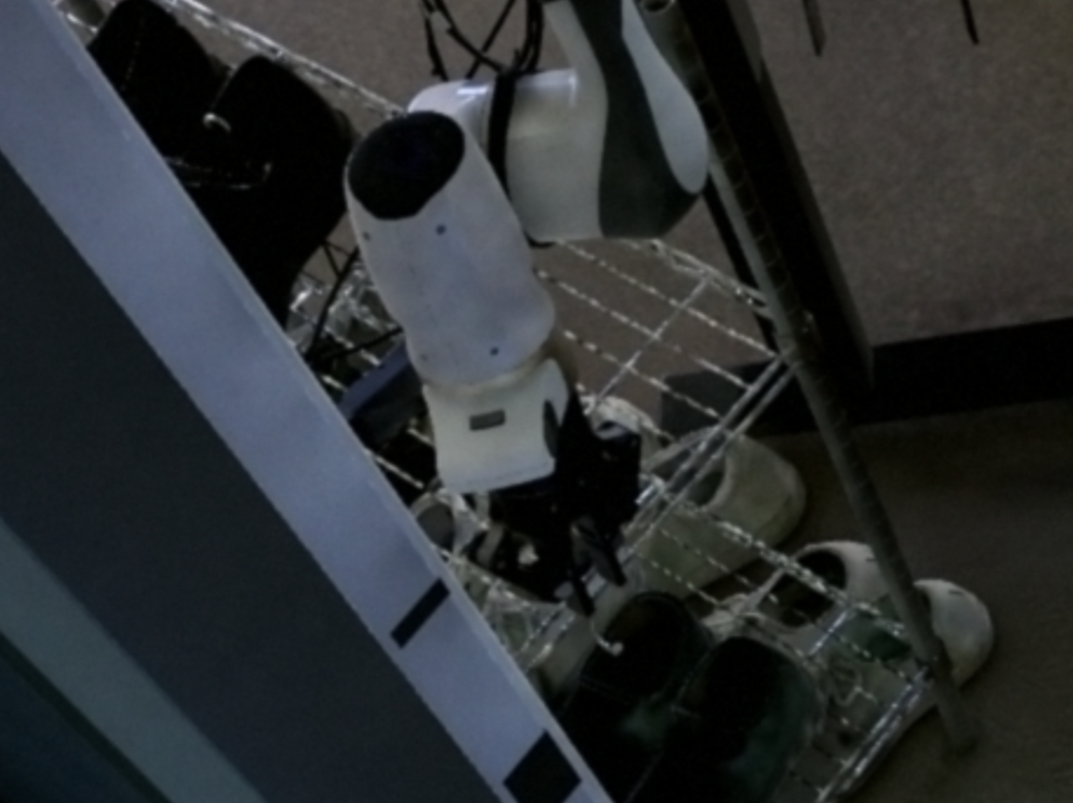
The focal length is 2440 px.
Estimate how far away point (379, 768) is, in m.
0.957
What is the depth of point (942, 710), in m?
2.059
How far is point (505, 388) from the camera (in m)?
1.376
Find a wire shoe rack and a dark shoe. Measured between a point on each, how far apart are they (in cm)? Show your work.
Wire shoe rack: pixel (928, 646), depth: about 197.3 cm
Dark shoe: pixel (736, 705), depth: about 198.1 cm
Offset in the image plane: about 16.3 cm
Depth offset = 198.1 - 197.3 = 0.8 cm
Total distance = sqrt(offset in the image plane^2 + depth offset^2) = sqrt(16.3^2 + 0.8^2) = 16.3 cm
